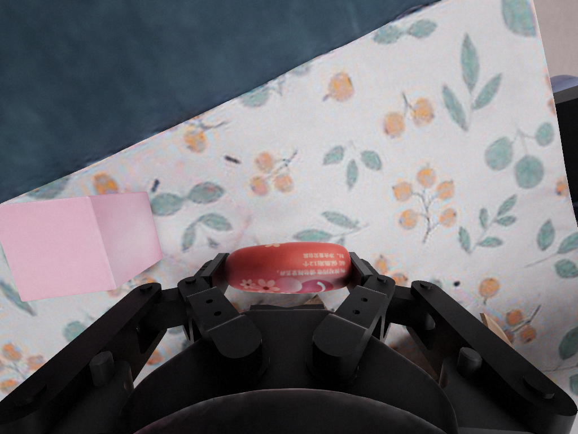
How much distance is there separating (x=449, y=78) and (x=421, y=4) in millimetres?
67

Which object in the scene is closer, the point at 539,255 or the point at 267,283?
the point at 267,283

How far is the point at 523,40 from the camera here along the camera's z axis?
187mm

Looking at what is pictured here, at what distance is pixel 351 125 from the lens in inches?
7.69

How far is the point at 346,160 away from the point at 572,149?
34.8 centimetres

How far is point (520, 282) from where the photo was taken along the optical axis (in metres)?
0.23

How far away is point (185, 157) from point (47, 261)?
0.405ft

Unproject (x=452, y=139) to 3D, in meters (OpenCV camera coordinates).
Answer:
(0.159, -0.075, 0.200)

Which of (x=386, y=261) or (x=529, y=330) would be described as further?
(x=529, y=330)

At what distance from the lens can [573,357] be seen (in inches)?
9.84

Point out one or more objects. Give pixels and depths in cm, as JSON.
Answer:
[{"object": "pink cube block", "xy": [43, 259], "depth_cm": 14.5}]

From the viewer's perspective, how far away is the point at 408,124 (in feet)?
0.65

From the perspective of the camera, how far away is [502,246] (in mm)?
222

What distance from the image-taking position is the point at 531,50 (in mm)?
189

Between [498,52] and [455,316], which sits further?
[498,52]

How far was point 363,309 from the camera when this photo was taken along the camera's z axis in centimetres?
7.4

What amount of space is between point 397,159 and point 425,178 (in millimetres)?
35

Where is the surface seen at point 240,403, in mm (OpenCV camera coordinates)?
(-6, 23, 26)
